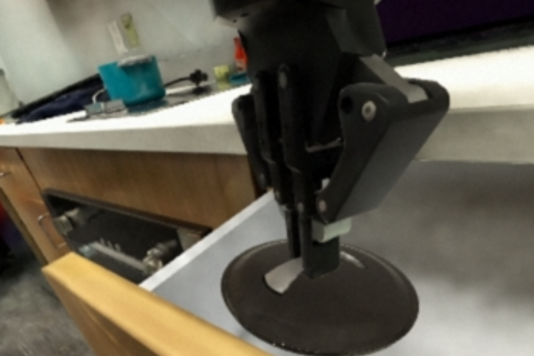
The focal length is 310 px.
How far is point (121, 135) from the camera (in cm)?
38.5
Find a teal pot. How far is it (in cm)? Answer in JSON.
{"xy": [123, 77], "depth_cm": 57.3}
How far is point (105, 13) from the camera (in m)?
1.261
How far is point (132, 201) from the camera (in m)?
0.508
